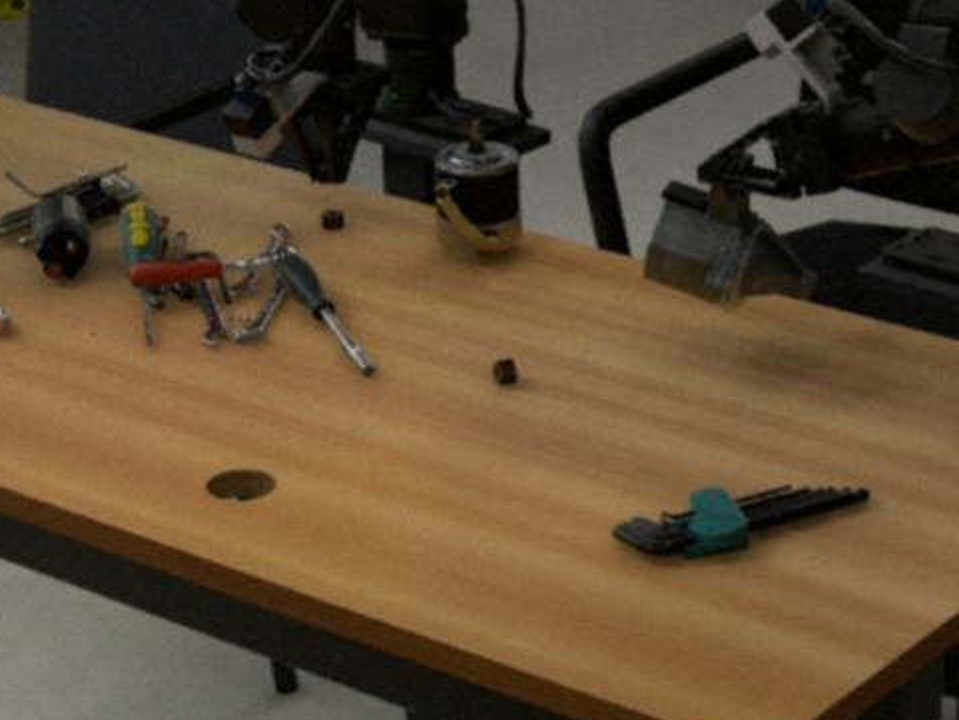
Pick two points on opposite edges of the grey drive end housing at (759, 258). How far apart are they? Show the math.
Actual span ≈ 12.6 cm
Opposite edges: (656, 219), (817, 281)
Apparent span = √((817 − 656)² + (281 − 219)²) = 173 px
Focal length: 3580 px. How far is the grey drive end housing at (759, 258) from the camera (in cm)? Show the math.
Depth = focal length × actual span / apparent span = 3580 × 12.6 / 173 = 260.7 cm
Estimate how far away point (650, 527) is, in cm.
242.5
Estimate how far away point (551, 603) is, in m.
2.349
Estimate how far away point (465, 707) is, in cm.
263.7
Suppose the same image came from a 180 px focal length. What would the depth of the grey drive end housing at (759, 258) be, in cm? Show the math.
Depth = focal length × actual span / apparent span = 180 × 12.6 / 173 = 13.1 cm
